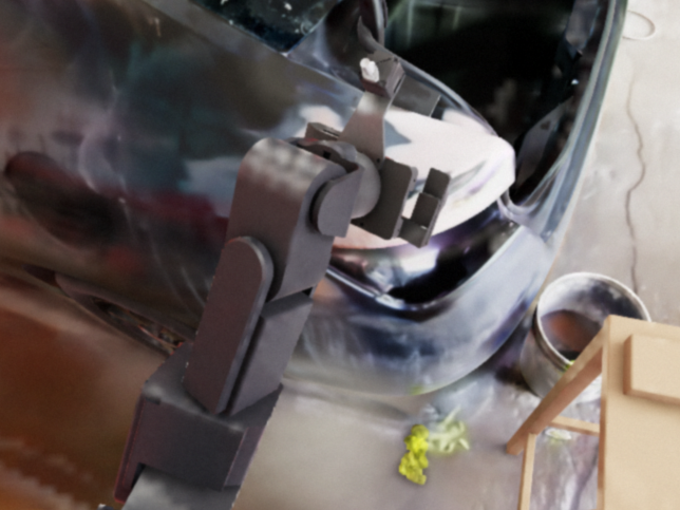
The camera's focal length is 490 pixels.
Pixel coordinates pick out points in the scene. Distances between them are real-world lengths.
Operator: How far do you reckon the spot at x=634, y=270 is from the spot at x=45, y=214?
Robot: 5.6 feet.
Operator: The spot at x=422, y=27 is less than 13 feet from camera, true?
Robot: Yes.
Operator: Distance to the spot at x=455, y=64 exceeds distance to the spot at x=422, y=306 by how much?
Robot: 2.7 feet.
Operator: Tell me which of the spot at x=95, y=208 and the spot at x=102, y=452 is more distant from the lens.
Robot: The spot at x=102, y=452.
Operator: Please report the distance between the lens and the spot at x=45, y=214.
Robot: 2.9 feet.
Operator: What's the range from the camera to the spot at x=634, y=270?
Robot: 5.4 feet.
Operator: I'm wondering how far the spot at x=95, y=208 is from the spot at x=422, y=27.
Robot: 4.2 feet.
